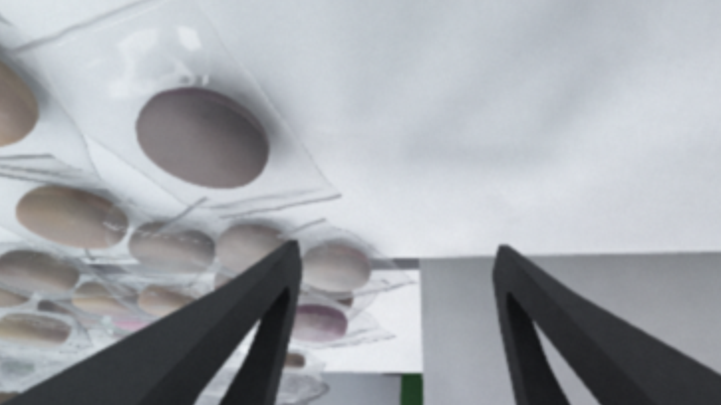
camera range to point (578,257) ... 7.8 inches
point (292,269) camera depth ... 4.4 inches
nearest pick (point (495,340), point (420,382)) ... point (495,340)
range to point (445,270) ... 8.2 inches
